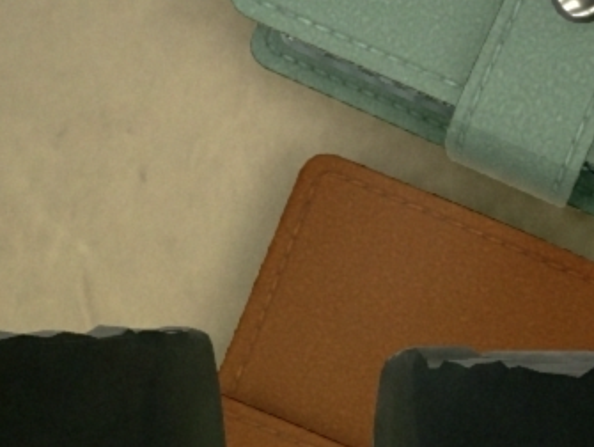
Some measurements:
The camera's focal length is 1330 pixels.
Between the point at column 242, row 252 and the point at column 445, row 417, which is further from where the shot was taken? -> The point at column 242, row 252
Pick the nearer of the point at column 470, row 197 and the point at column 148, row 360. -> The point at column 148, row 360
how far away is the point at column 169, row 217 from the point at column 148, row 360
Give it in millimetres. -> About 163 mm
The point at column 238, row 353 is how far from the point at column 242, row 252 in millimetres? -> About 26 mm
